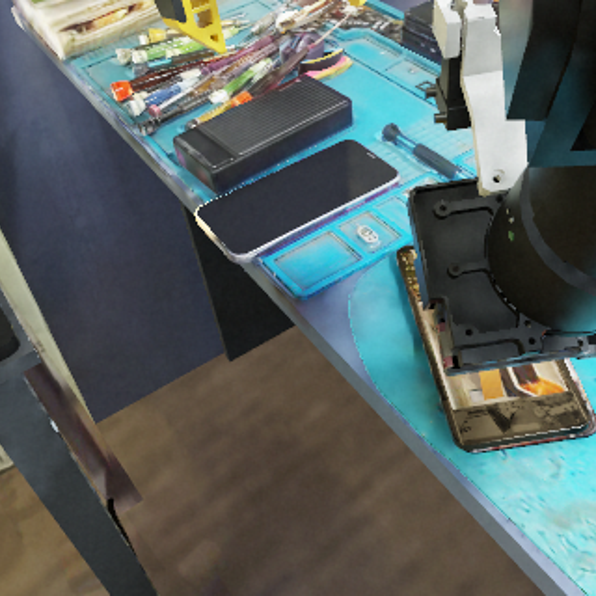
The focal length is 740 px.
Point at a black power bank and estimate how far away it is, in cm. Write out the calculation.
Location: (224, 168)
Opposite edges: (188, 170), (342, 93)
Span in the image = √((342 - 188)² + (170 - 93)²) = 172 px
True span ≈ 13.8 cm
Distance from the camera = focal length × true span / span in the image = 740 × 13.8 / 172 = 59.4 cm
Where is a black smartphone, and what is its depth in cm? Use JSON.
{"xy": [228, 224], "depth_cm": 52.0}
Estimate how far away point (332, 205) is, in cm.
51.8
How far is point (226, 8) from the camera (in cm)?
78.7
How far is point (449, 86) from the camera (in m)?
0.285
